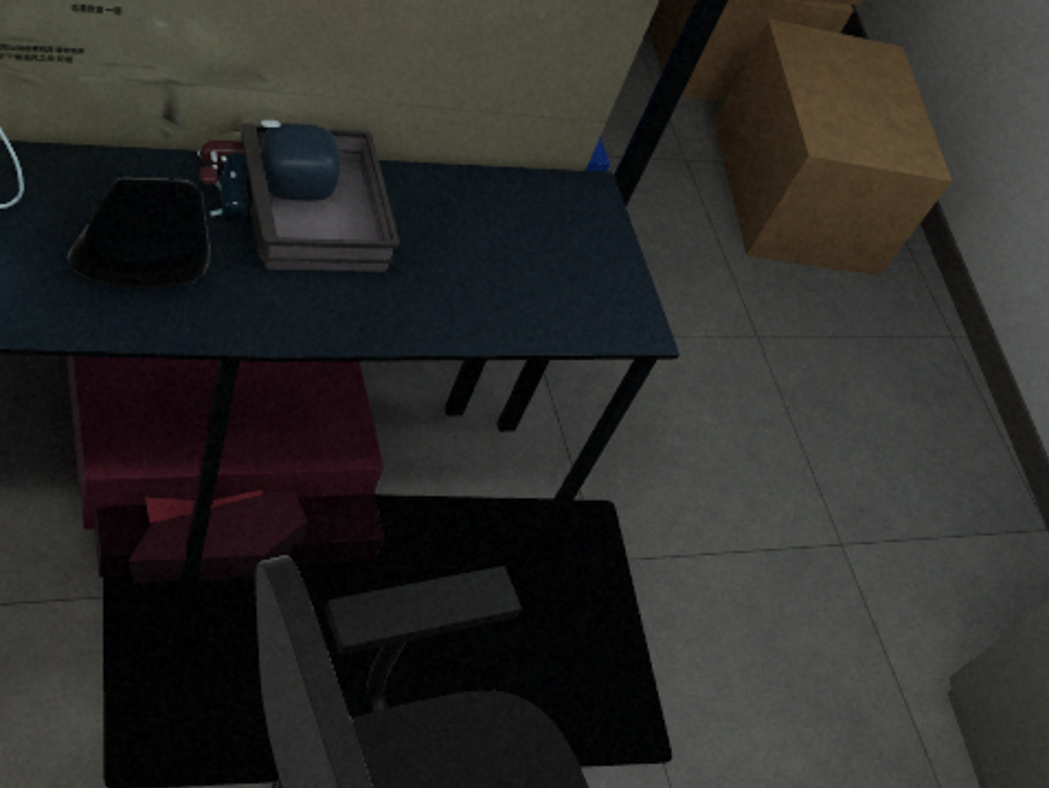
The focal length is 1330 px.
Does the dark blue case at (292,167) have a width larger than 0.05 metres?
yes
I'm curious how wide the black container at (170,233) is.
Maybe 0.17 metres.
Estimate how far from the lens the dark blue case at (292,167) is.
About 1.95 metres.
